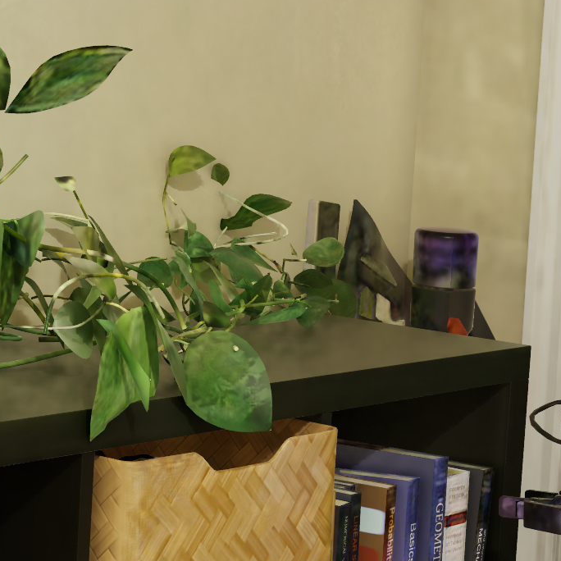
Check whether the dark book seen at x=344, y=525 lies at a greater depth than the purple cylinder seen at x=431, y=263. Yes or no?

No

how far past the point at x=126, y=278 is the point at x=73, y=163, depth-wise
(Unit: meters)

0.44 m

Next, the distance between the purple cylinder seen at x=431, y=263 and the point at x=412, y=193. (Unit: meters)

0.24 m

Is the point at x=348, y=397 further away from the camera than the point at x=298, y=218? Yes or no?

No

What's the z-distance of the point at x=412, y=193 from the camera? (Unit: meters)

3.03 m

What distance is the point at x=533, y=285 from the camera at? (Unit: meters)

2.91 m

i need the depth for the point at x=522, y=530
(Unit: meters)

2.94 m

